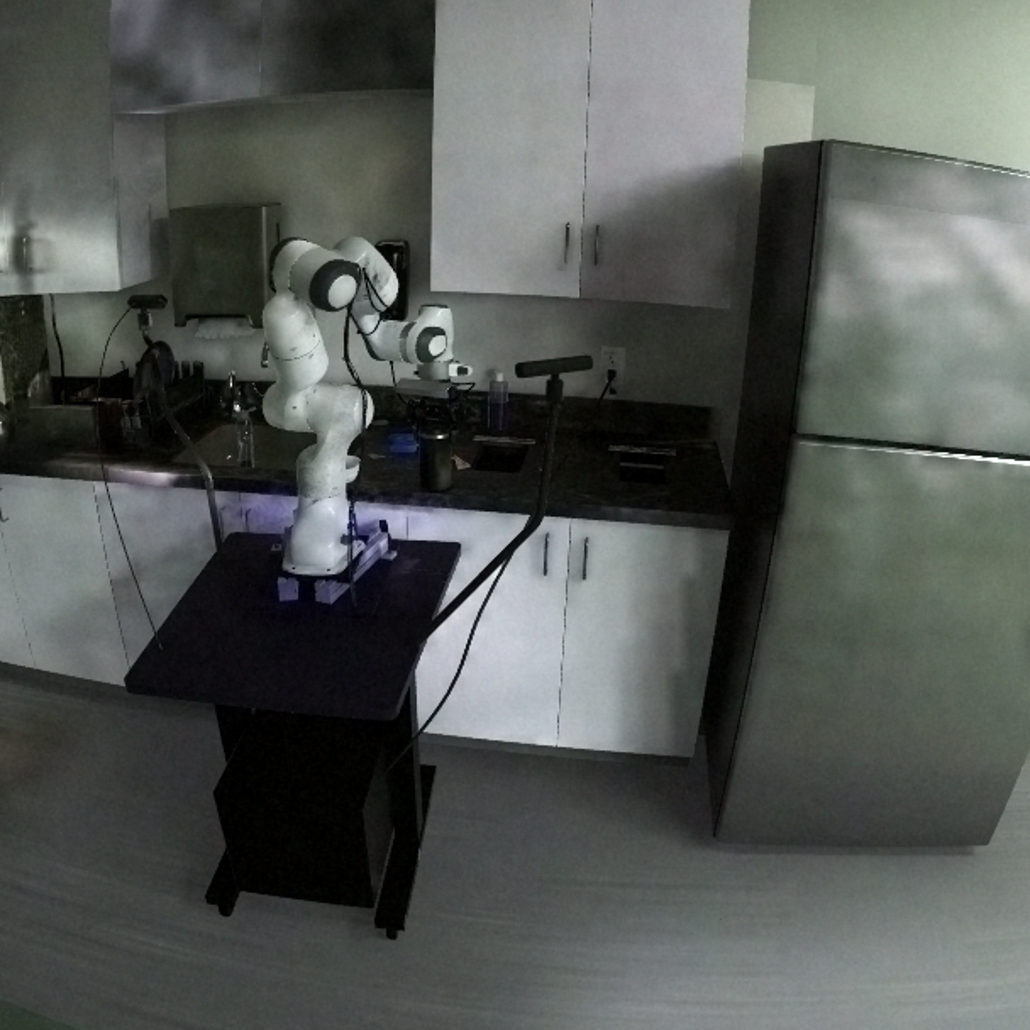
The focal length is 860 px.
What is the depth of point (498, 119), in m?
2.014
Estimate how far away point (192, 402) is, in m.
2.617
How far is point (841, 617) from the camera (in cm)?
182.0
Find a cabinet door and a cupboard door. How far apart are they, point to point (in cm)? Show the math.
Cabinet door: at (686, 134), depth ≈ 197.4 cm
Cupboard door: at (620, 603), depth ≈ 220.4 cm
Difference in the image plane ≈ 119.0 cm
Depth difference = 220.4 - 197.4 = 23.0 cm
Total distance = √(difference in the image plane² + depth difference²) = √(119.0² + 23.0²) = 121.2 cm
